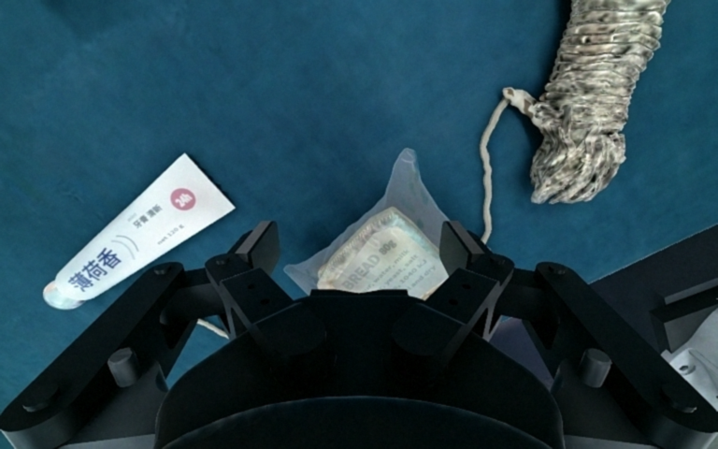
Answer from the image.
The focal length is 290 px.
The gripper-frame move from the fingertips to the rope cord at 487,131 is 3.6 inches to the right, 1.8 inches up and 2.8 inches forward.
To aim the arm at the coiled rope at 616,51, jog it 5.3 inches to the right and 3.5 inches up.
The gap from the gripper tips to the white toothpaste tube at 174,216 is around 6.4 inches.
Moving straight along its axis, the tool tip reaches the level of the coiled rope at 616,51 after 1.3 inches.
The straight-line distance between the gripper tips and the surface at 268,156 is 4.3 inches.
The gripper is lined up with the surface at 467,98 once it moves 2.9 inches to the right and 2.7 inches up.
The lateral correction needed for the surface at 53,37 is to the left.
